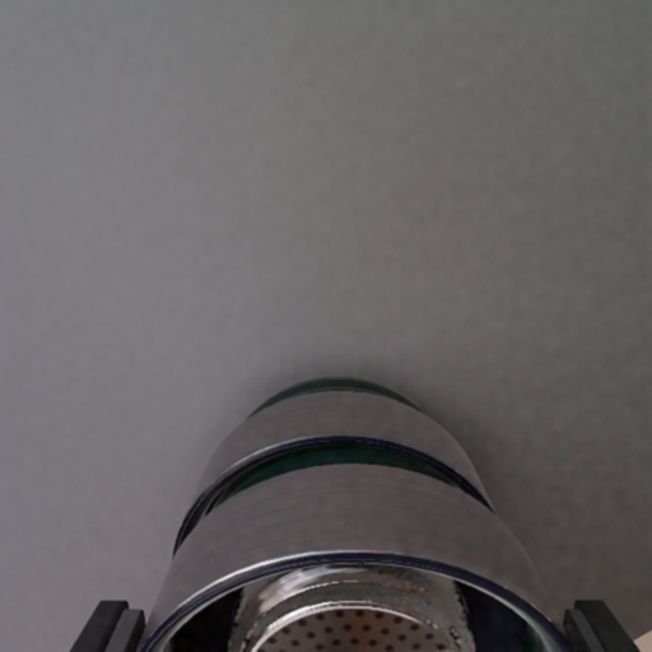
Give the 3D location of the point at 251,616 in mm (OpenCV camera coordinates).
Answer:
(-12, 46, 79)

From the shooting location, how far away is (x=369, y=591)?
0.244 ft

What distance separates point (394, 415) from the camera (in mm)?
100

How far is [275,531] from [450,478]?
0.040m

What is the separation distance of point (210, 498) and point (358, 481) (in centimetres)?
3.5

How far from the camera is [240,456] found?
9.3cm

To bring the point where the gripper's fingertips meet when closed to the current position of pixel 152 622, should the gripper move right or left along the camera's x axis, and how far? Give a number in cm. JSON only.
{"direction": "left", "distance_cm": 2.9}

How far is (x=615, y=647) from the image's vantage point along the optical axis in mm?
73

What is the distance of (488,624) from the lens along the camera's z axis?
0.286 ft

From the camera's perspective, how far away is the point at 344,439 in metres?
0.089

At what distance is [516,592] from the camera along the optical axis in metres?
0.064

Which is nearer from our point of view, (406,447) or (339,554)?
(339,554)

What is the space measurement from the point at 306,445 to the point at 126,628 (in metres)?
0.039

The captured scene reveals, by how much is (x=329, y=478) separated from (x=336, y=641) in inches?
0.96

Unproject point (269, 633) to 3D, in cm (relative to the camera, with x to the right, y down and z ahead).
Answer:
(-0.9, 4.6, 7.5)

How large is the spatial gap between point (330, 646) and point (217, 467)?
38 mm

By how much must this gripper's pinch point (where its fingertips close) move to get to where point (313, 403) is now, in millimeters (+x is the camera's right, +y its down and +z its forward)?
(-7, -36, 10)

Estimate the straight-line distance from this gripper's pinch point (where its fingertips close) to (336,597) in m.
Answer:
0.023

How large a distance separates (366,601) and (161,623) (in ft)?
0.094

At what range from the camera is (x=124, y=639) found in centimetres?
7.5

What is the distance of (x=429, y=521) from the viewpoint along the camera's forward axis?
0.224 ft

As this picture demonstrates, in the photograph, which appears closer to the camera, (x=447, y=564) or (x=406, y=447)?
(x=447, y=564)

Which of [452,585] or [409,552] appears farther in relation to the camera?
[452,585]

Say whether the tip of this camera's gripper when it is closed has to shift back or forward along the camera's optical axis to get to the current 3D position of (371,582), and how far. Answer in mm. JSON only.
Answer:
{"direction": "back", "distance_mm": 17}

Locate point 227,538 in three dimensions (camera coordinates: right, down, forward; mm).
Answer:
(-14, 30, 71)
